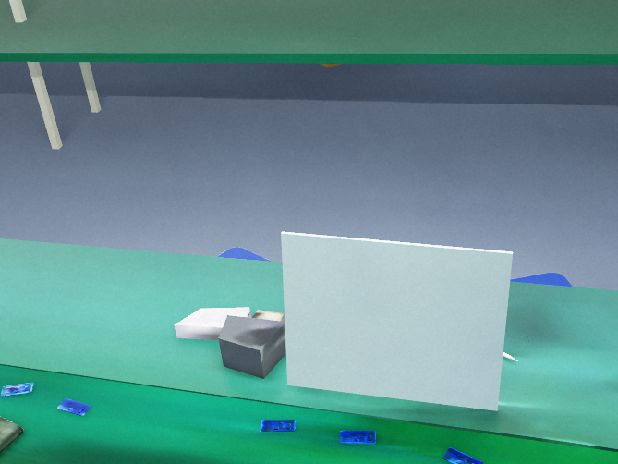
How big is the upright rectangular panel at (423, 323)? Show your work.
Actual size ~ 38.2 cm
Edges: (284, 312), (505, 331)
Size in the image = sqrt((505 - 284)**2 + (331 - 312)**2) = 222 px
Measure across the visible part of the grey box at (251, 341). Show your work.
Actual size ~ 11.5 cm
Edges: (248, 374), (255, 317)
Size in the image = sqrt((255 - 248)**2 + (374 - 317)**2) = 57 px
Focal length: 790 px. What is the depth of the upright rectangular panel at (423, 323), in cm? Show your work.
Depth = focal length * actual size / size in the image = 790 * 38.2 / 222 = 135.9 cm
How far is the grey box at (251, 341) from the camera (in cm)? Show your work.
Depth = focal length * actual size / size in the image = 790 * 11.5 / 57 = 159.4 cm
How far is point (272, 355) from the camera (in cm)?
159.0
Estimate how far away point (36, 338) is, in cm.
177.2
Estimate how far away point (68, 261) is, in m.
2.020
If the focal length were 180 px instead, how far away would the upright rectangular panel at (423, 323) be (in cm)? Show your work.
Depth = focal length * actual size / size in the image = 180 * 38.2 / 222 = 31.0 cm
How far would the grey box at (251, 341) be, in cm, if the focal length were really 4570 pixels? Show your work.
Depth = focal length * actual size / size in the image = 4570 * 11.5 / 57 = 922.0 cm
